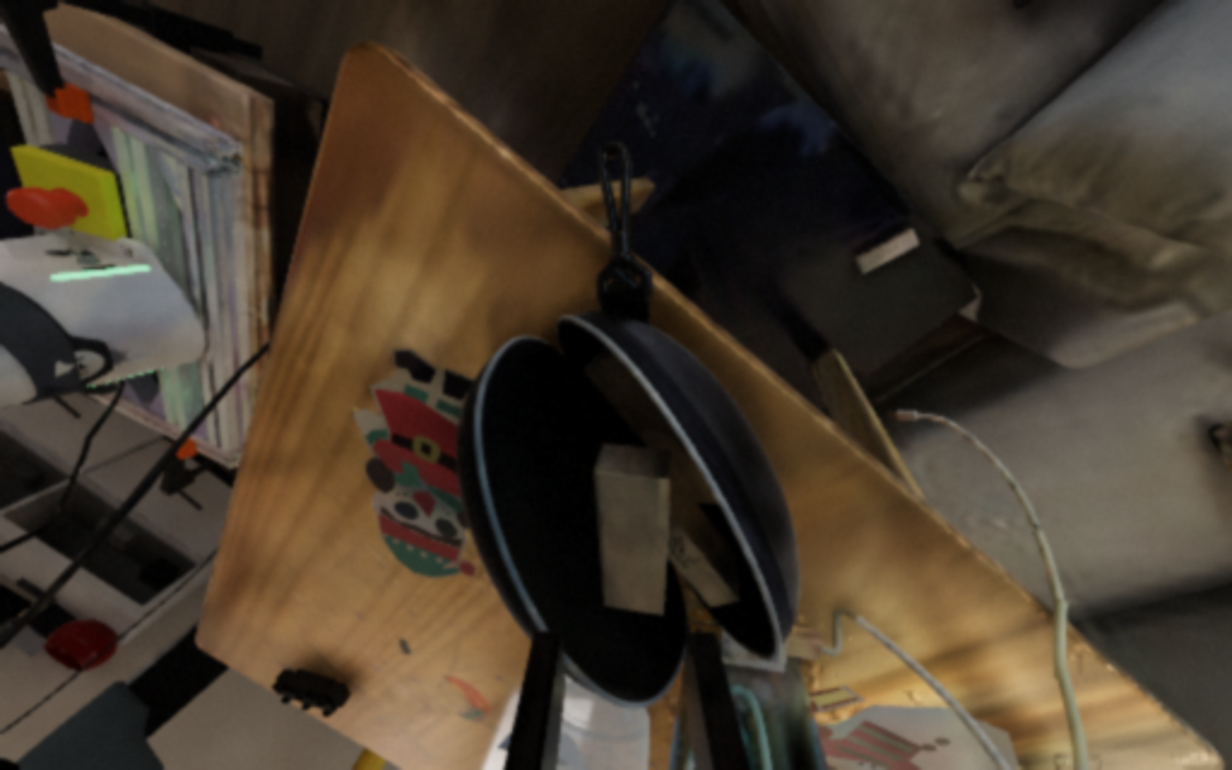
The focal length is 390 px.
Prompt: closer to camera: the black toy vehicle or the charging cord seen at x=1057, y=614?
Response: the charging cord

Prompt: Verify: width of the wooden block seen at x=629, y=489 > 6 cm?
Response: no

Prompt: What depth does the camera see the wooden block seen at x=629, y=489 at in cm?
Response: 12.6 cm

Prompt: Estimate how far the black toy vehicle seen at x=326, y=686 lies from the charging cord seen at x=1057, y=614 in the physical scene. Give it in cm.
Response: 53.7 cm

